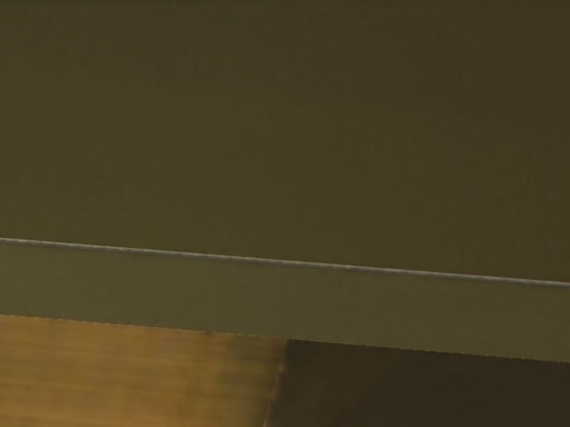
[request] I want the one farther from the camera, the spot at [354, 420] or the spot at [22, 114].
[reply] the spot at [354, 420]
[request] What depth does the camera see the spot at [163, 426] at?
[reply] 0.471 m
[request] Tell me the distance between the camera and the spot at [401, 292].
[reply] 0.300 m
